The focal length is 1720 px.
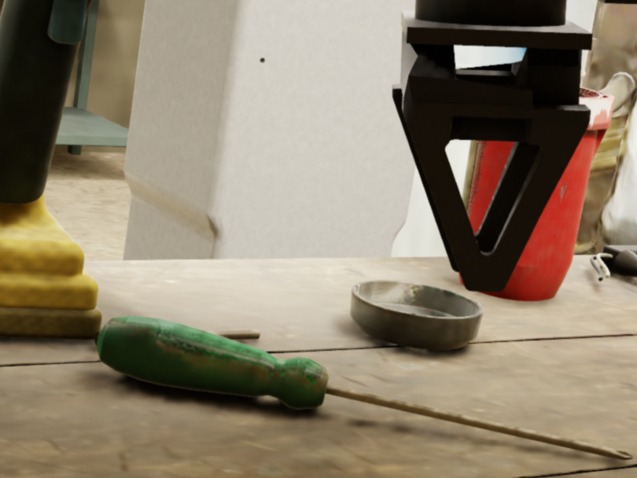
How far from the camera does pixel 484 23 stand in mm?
624

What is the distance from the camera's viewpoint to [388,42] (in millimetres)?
1317

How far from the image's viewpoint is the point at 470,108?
0.617 metres

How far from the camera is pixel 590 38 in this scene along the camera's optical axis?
60.1 cm

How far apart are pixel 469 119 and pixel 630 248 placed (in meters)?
0.420

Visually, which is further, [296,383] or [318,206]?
[318,206]

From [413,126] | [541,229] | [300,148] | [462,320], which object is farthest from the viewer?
[300,148]

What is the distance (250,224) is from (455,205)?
2.179 feet

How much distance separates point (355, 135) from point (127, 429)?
2.356 ft

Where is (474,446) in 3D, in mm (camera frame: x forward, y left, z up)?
(669, -61, -81)

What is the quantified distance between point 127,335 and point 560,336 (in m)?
0.267

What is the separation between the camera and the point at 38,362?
2.262 feet

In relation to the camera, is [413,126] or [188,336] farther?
[188,336]

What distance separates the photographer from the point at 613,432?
2.337 feet

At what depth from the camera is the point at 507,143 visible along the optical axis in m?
0.891

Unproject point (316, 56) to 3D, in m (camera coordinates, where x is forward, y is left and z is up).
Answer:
(1.286, 0.001, 0.137)

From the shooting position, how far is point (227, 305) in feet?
2.683

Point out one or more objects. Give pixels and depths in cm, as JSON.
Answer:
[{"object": "green handled screwdriver", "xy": [138, 344], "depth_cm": 67.2}, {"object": "grey ring", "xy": [404, 314], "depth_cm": 77.9}]
